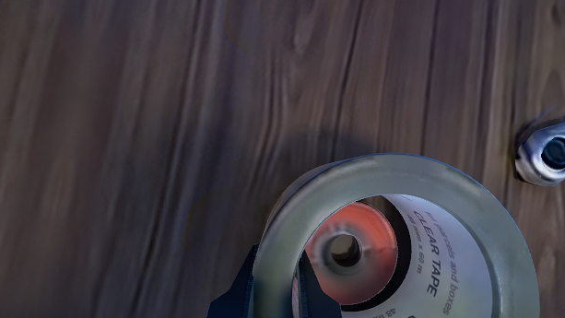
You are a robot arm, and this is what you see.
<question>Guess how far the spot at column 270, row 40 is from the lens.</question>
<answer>Estimated at 0.179 m.</answer>
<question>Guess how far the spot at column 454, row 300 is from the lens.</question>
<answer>Estimated at 0.114 m.</answer>
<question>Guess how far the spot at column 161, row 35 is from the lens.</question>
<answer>Estimated at 0.177 m.</answer>
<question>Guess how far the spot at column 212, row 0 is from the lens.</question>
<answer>Estimated at 0.180 m.</answer>
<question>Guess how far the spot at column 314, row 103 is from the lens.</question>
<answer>Estimated at 0.177 m.</answer>
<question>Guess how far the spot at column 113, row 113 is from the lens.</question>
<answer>Estimated at 0.172 m.</answer>
